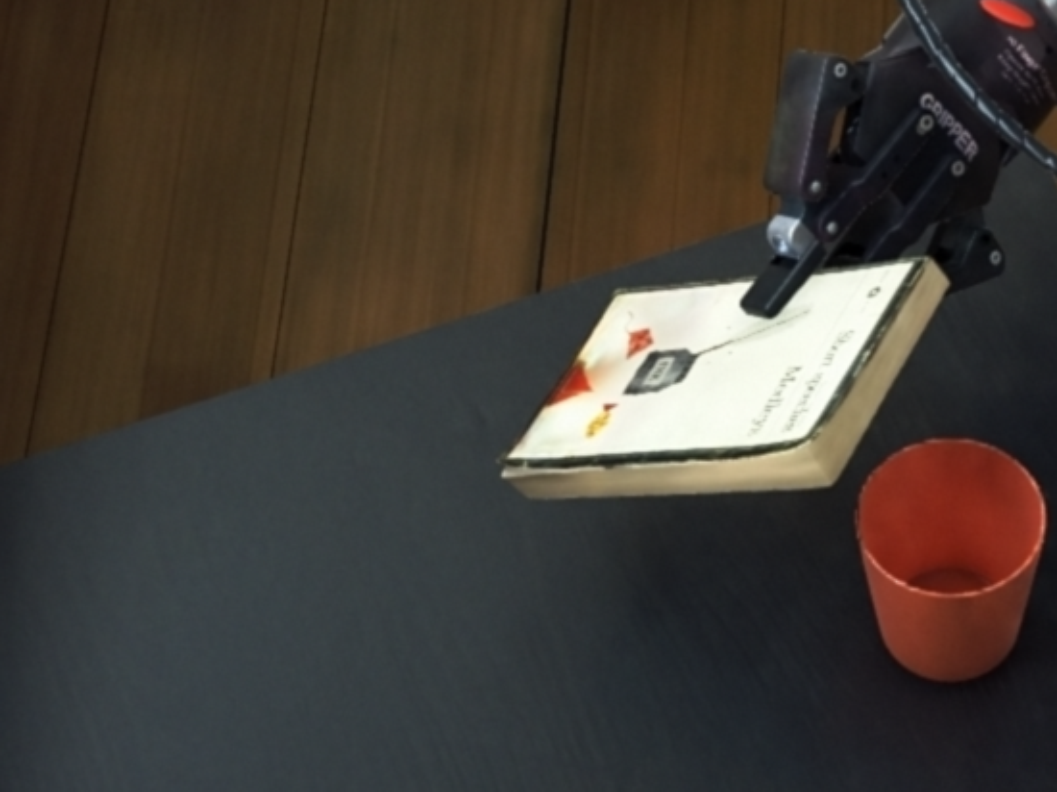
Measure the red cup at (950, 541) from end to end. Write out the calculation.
True size ≈ 10.0 cm
Opposite edges: (950, 438), (950, 680)
Size in the image = 680 - 438 = 242 px
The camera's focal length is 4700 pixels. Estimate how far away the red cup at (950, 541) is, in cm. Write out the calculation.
Distance from the camera = focal length * true size / size in the image = 4700 * 10.0 / 242 = 194.2 cm
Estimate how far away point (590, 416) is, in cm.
190.2
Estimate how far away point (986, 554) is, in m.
1.950
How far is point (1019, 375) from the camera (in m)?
2.027
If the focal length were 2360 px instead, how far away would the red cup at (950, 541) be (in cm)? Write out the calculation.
Distance from the camera = focal length * true size / size in the image = 2360 * 10.0 / 242 = 97.5 cm
